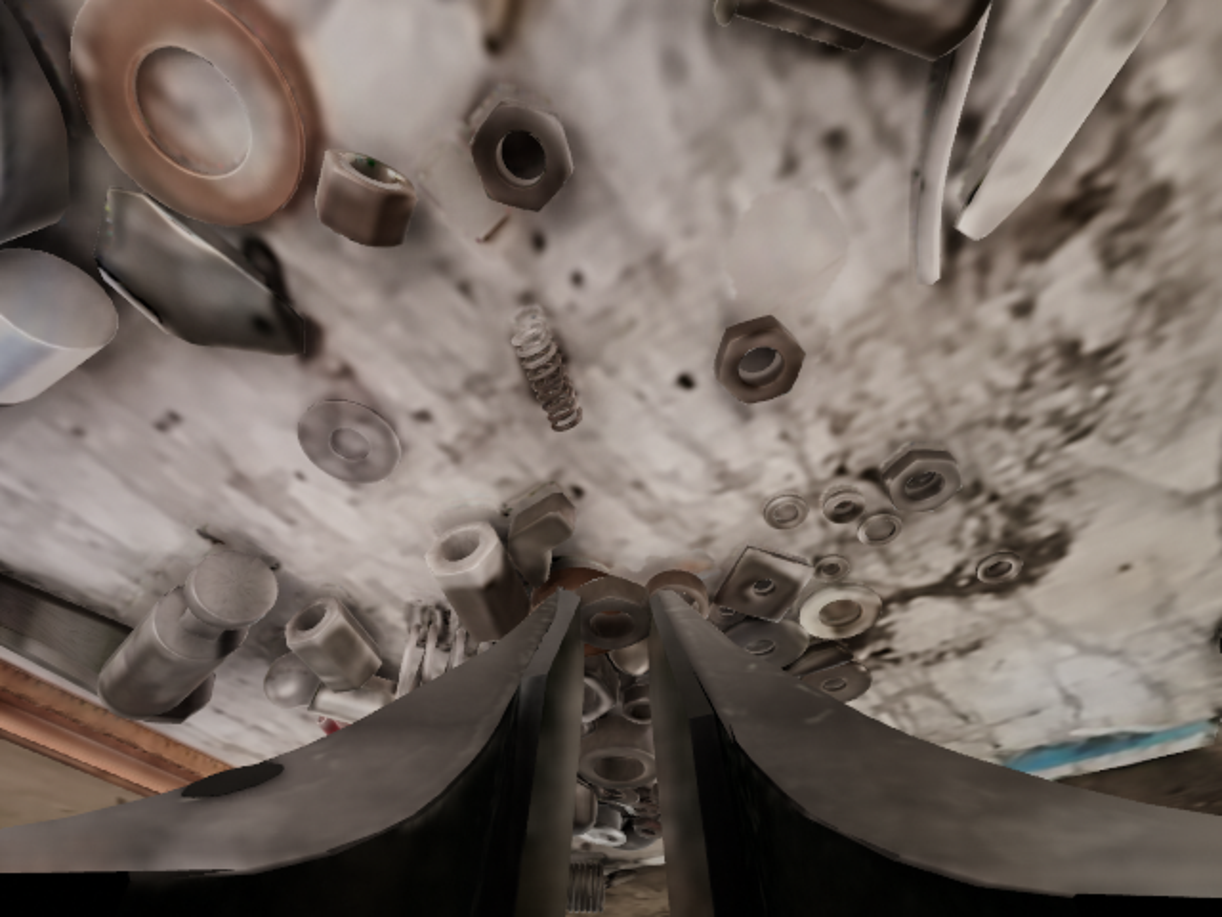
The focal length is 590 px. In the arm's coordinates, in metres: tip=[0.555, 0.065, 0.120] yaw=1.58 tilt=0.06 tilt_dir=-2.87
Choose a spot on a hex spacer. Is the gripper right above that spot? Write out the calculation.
Hex spacer: at (493, 602)
Spot straight below the gripper: (613, 490)
Error right in the image ≈ -0.025 m
Error up in the image ≈ -0.018 m
Image right, in the arm's axes = (cos(yaw), sin(yaw)) = (cos(1.58), sin(1.58)) = (-0.009, 1.000)
Image up, in the arm's axes = (-sin(yaw), cos(yaw)) = (-1.000, -0.009)
Move = error right · image right + error up · image up = -0.025 · (-0.009, 1.000) + (-0.018) · (-1.000, -0.009) = (0.018, -0.025) m
Target = tip + move = (0.555, 0.065) + (0.018, -0.025) = (0.573, 0.040) m
Distance to move = √(0.018² + (-0.025)²) = 0.031 m
Lined up (within 0.02 m)? 0.031 ≥ 0.02, so no
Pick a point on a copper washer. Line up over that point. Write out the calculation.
Copper washer: at (264, 90)
Spot straight below the gripper: (613, 490)
Error right in the image ≈ -0.049 m
Error up in the image ≈ 0.075 m
Image right, in the arm's axes = (cos(yaw), sin(yaw)) = (cos(1.58), sin(1.58)) = (-0.009, 1.000)
Image up, in the arm's axes = (-sin(yaw), cos(yaw)) = (-1.000, -0.009)
Move = error right · image right + error up · image up = -0.049 · (-0.009, 1.000) + 0.075 · (-1.000, -0.009) = (-0.075, -0.050) m
Target = tip + move = (0.555, 0.065) + (-0.075, -0.050) = (0.480, 0.015) m
Distance to move = √((-0.075)² + (-0.050)²) = 0.090 m
Lined up to begin with (within 0.02 m)? 0.090 ≥ 0.02, so no
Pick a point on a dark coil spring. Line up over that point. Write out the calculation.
Dark coil spring: at (589, 881)
Spot straight below the gripper: (613, 490)
Error right in the image ≈ -0.010 m
Error up in the image ≈ -0.191 m
Image right, in the arm's axes = (cos(yaw), sin(yaw)) = (cos(1.58), sin(1.58)) = (-0.009, 1.000)
Image up, in the arm's axes = (-sin(yaw), cos(yaw)) = (-1.000, -0.009)
Move = error right · image right + error up · image up = -0.010 · (-0.009, 1.000) + (-0.191) · (-1.000, -0.009) = (0.191, -0.008) m
Target = tip + move = (0.555, 0.065) + (0.191, -0.008) = (0.746, 0.057) m
Distance to move = √(0.191² + (-0.008)²) = 0.191 m
Lined up to begin with (within 0.02 m)? 0.191 ≥ 0.02, so no
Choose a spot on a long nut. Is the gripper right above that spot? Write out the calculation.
Long nut: at (317, 635)
Spot straight below the gripper: (613, 490)
Error right in the image ≈ -0.069 m
Error up in the image ≈ -0.033 m
Image right, in the arm's axes = (cos(yaw), sin(yaw)) = (cos(1.58), sin(1.58)) = (-0.009, 1.000)
Image up, in the arm's axes = (-sin(yaw), cos(yaw)) = (-1.000, -0.009)
Move = error right · image right + error up · image up = -0.069 · (-0.009, 1.000) + (-0.033) · (-1.000, -0.009) = (0.034, -0.069) m
Target = tip + move = (0.555, 0.065) + (0.034, -0.069) = (0.589, -0.004) m
Distance to move = √(0.034² + (-0.069)²) = 0.077 m
Lined up (within 0.02 m)? 0.077 ≥ 0.02, so no
